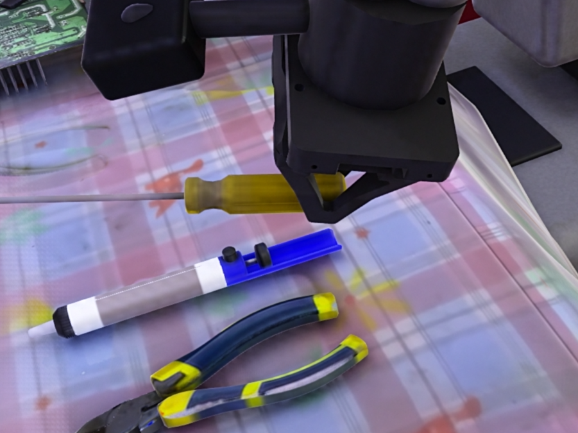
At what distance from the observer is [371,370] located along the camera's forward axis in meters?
0.482

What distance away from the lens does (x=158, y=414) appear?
0.468 meters

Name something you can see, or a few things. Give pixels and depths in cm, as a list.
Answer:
- yellow screwdriver [276, 190]: 41.4 cm

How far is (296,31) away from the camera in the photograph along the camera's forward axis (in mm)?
327

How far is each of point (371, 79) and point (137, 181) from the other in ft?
1.168

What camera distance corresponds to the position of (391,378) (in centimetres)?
47.6

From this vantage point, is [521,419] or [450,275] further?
[450,275]

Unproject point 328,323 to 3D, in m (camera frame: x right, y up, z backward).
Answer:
(0.024, -0.064, -0.516)

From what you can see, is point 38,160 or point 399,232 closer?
point 399,232

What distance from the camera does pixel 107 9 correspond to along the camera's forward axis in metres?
0.332

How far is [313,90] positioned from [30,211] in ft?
1.189

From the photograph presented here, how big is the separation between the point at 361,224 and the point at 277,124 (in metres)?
0.229

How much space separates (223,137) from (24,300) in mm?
194

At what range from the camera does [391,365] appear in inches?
18.98

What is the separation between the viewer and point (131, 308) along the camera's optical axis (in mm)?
525

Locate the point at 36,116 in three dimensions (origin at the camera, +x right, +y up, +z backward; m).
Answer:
(-0.207, 0.082, -0.723)

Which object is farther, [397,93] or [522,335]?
[522,335]

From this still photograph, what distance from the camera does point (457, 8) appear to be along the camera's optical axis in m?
0.305
